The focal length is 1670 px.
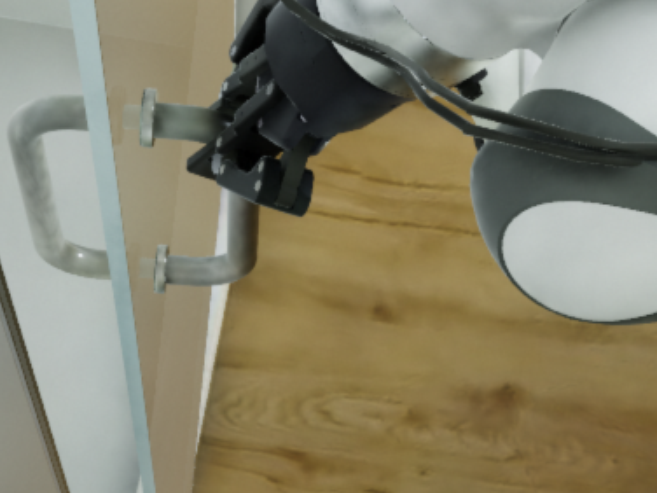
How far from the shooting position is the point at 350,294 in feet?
6.78

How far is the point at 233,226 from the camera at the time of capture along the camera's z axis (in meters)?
0.97

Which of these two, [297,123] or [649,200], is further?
[297,123]

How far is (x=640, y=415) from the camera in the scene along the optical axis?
6.651 ft

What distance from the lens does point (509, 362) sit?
6.707 feet

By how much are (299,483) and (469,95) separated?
1.28 metres

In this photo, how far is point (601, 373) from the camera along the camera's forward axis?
204.6cm

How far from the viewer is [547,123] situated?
609mm

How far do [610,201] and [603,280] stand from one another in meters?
0.03

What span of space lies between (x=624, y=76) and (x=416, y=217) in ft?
4.90

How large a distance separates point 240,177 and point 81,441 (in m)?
1.21

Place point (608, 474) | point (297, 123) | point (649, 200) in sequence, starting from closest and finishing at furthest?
point (649, 200)
point (297, 123)
point (608, 474)

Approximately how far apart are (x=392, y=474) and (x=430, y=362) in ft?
0.49

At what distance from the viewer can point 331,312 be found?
2057 millimetres

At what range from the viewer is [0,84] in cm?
214.7

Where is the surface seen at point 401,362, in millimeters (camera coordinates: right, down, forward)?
(88, 142, 2036)

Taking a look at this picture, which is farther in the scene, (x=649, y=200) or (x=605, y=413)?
(x=605, y=413)

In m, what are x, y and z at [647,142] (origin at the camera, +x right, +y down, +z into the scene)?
(0.114, -0.037, 0.592)

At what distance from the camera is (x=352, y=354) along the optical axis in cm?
203.6

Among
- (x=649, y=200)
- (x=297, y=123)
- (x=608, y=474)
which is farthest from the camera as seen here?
(x=608, y=474)

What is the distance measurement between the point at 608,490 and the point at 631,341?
194 millimetres

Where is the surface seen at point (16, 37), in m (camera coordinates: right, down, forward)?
(-0.406, -0.272, 2.176)
